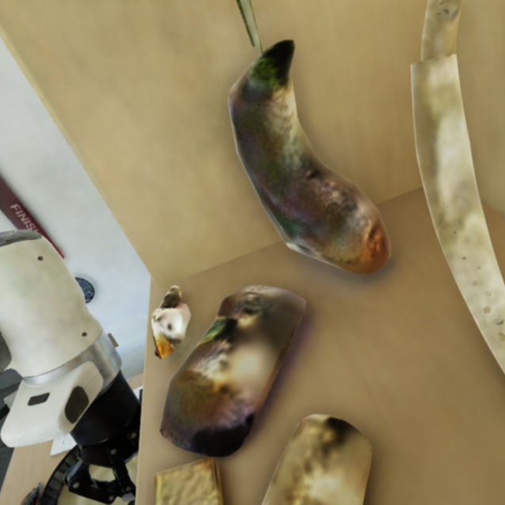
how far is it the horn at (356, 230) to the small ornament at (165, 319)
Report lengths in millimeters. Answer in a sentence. From the horn at (356, 230) to the small ornament at (165, 319) it is 117 millimeters.
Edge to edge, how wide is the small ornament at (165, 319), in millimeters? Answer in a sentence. The small ornament at (165, 319) is approximately 21 millimeters in width.
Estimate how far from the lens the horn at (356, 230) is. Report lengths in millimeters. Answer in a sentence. The z-distance from the camera to the horn at (356, 230) is 220 millimeters.
